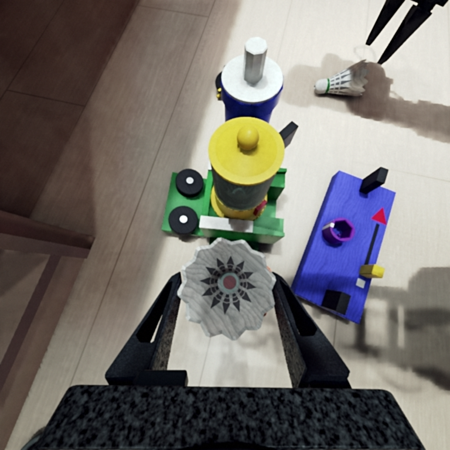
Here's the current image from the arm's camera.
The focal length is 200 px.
Tell me how far into the scene the blue tube at (261, 112) sits, measured from the camera.
Estimated at 26.0 cm.
In terms of depth, which comes first from the camera: the shuttlecock at (237, 273) or the white stopper at (258, 71)?
The shuttlecock, I think.
Please tell me how long the blue rectangular board at (342, 221) is.
Probably 24.1 cm.
What does the shuttlecock at (237, 273) measure across?
6.1 cm wide.
